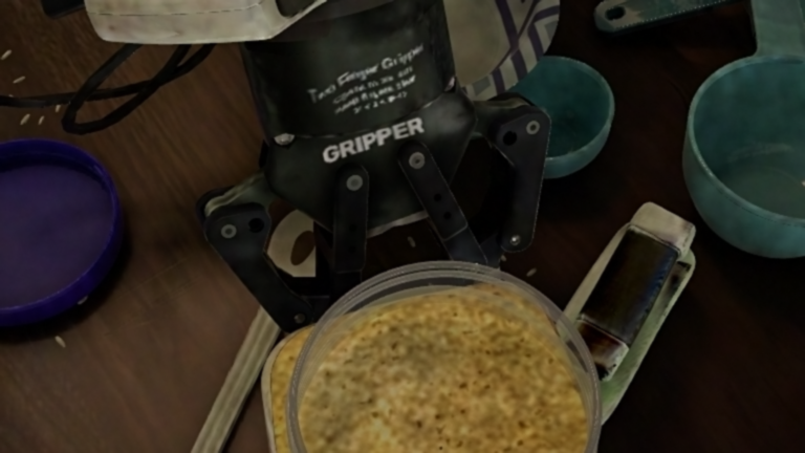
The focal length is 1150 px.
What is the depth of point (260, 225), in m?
0.423
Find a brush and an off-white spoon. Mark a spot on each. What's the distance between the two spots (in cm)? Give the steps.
Brush: pixel (613, 339), depth ≈ 43.8 cm
Off-white spoon: pixel (237, 385), depth ≈ 49.2 cm
Offset in the image plane ≈ 15.3 cm
Depth offset = 49.2 - 43.8 = 5.4 cm
Distance = √(offset in the image plane² + depth offset²) = √(15.3² + 5.4²) = 16.2 cm
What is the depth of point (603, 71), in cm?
58.9
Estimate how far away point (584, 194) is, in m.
0.549
